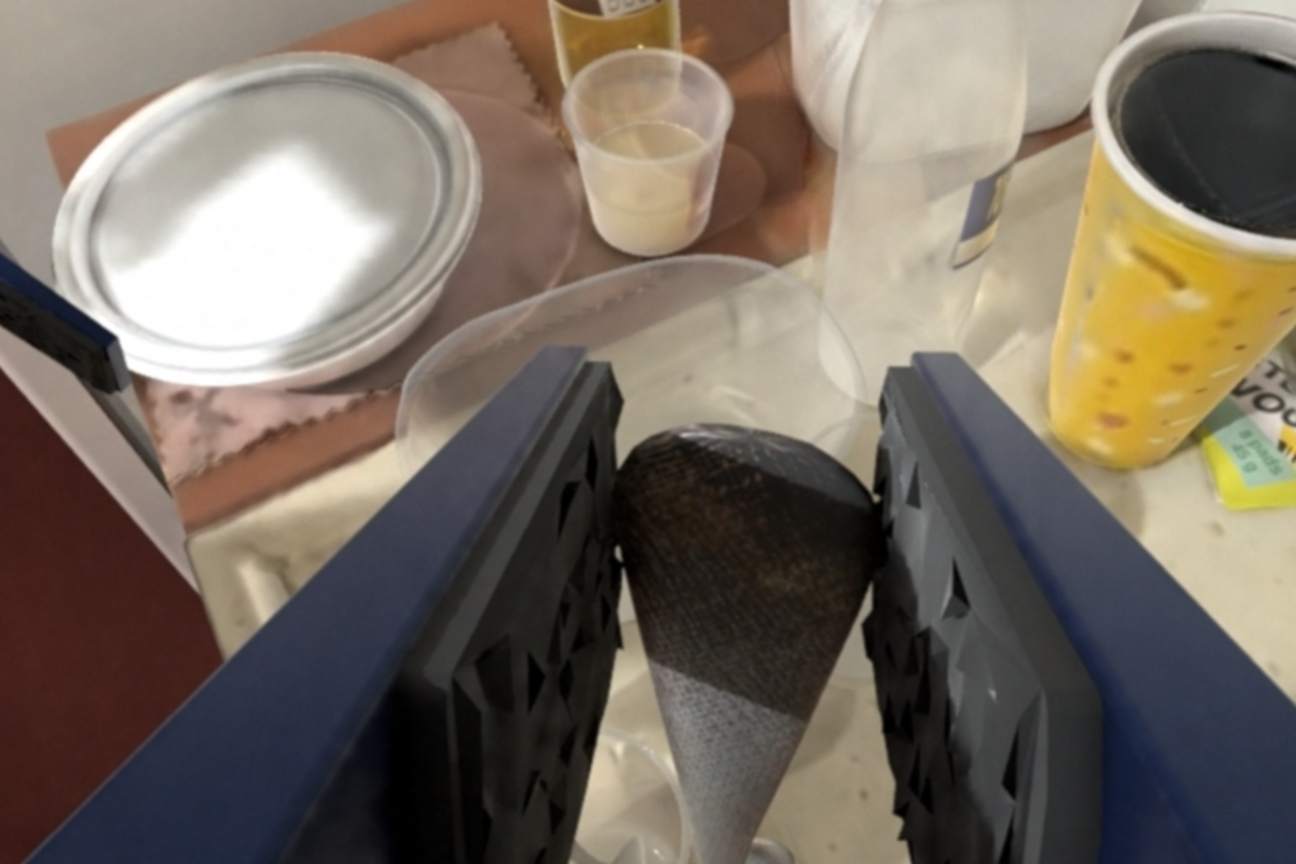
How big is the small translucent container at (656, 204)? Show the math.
Actual size ≈ 9.8 cm
Opposite edges: (630, 49), (688, 244)
Apparent size = sqrt((688 - 630)^2 + (244 - 49)^2) = 203 px
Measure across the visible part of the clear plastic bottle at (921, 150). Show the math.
Actual size ≈ 6.7 cm
Opposite edges: (839, 140), (1015, 163)
Apparent size = sqrt((1015 - 839)^2 + (163 - 140)^2) = 177 px
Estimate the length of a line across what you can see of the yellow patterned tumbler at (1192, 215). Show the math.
Actual size ≈ 11.0 cm
Opposite edges: (1090, 105), (1294, 325)
Apparent size = sqrt((1294 - 1090)^2 + (325 - 105)^2) = 300 px
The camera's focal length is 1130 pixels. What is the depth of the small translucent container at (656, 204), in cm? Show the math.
Depth = focal length * actual size / apparent size = 1130 * 9.8 / 203 = 54.6 cm
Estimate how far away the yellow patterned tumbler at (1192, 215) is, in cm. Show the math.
Depth = focal length * actual size / apparent size = 1130 * 11.0 / 300 = 41.4 cm
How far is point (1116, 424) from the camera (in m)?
0.487
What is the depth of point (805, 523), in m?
0.080
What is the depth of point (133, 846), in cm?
3.1
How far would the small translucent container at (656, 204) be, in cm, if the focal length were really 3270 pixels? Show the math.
Depth = focal length * actual size / apparent size = 3270 * 9.8 / 203 = 157.9 cm
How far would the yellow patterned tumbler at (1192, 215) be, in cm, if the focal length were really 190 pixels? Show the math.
Depth = focal length * actual size / apparent size = 190 * 11.0 / 300 = 7.0 cm
